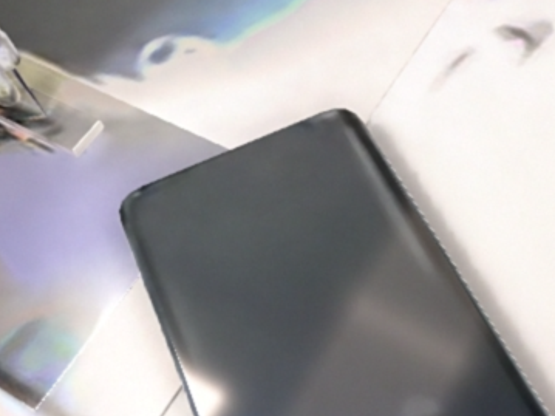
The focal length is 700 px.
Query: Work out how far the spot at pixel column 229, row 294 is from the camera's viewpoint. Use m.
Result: 0.182
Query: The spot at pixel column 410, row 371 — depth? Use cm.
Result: 16.2
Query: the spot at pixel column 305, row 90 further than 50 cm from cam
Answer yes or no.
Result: No
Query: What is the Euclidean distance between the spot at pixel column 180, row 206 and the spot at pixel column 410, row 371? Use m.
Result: 0.079
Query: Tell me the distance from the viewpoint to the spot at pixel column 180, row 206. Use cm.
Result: 19.9
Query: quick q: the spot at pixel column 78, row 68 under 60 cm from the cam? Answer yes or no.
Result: Yes
